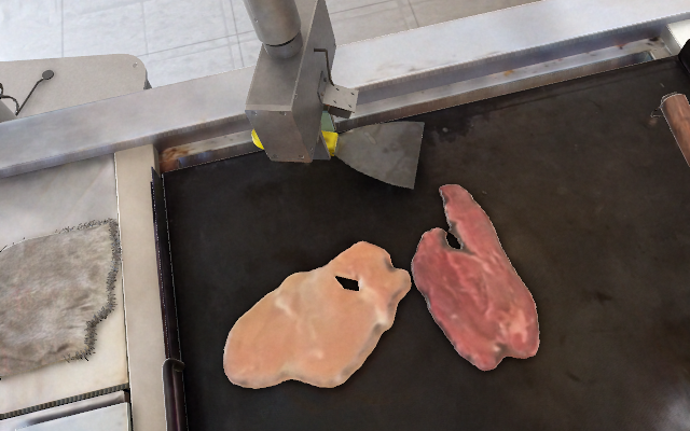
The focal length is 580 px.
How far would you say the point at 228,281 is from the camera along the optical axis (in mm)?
640

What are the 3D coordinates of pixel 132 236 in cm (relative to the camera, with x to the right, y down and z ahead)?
(-24.6, 2.4, 67.3)

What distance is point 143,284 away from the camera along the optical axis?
25.40 inches

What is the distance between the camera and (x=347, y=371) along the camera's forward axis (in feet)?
1.90

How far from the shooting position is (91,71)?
4.596 ft

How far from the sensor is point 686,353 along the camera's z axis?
1.880 ft

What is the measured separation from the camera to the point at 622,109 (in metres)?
0.71

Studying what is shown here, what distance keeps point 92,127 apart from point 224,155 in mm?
165

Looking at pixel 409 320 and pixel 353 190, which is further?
pixel 353 190

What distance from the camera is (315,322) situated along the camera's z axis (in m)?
0.60

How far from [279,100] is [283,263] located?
0.21m

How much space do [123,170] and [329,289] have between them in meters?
0.30

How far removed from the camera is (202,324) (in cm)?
61.9

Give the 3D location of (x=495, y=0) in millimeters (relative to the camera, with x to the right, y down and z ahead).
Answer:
(509, -728, 1968)

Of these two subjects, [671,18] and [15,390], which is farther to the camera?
[671,18]

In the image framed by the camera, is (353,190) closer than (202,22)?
Yes

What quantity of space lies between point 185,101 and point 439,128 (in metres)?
0.32
